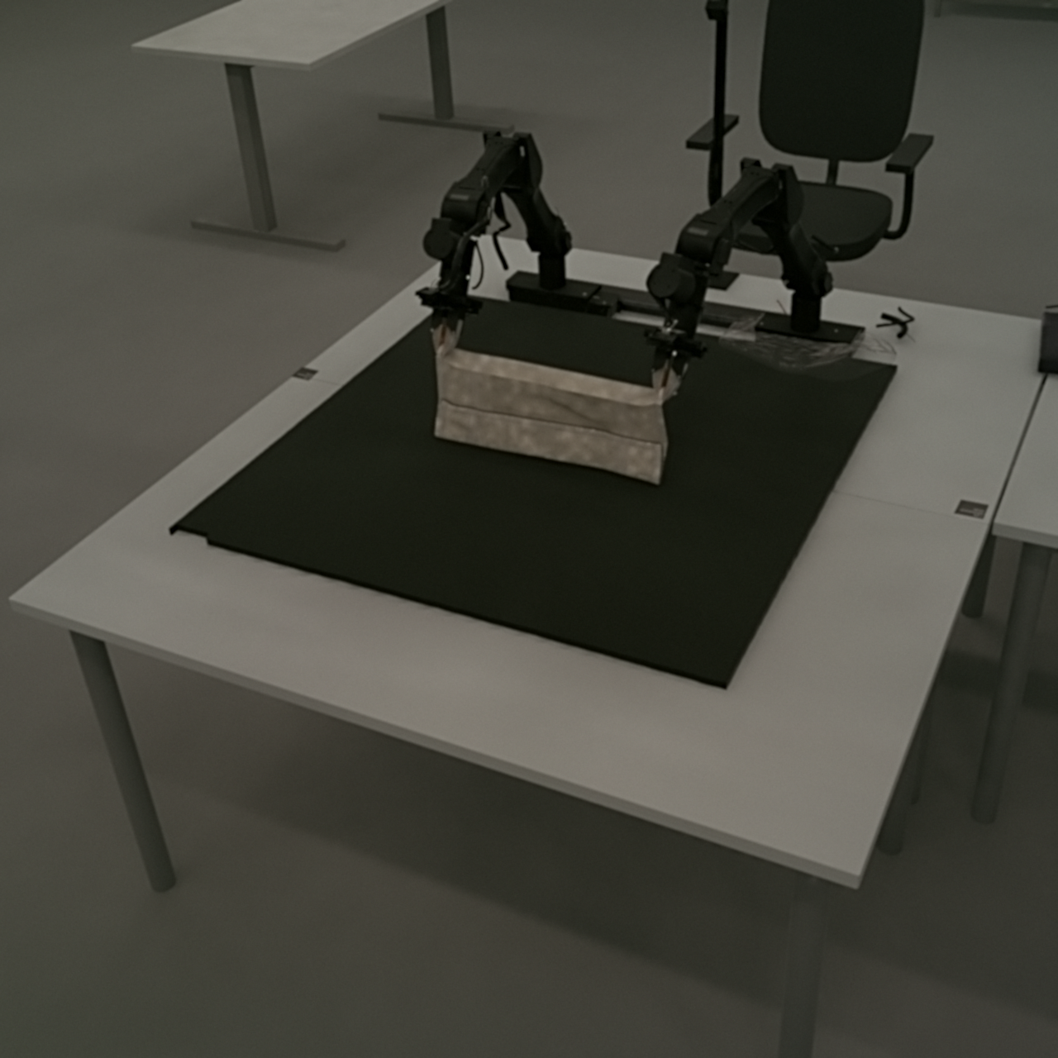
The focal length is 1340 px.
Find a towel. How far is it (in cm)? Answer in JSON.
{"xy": [536, 398], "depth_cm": 236.4}
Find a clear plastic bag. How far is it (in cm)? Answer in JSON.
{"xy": [841, 368], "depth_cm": 254.6}
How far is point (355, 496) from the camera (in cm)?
232.3
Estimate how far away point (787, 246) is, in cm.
246.0
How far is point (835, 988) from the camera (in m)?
2.32
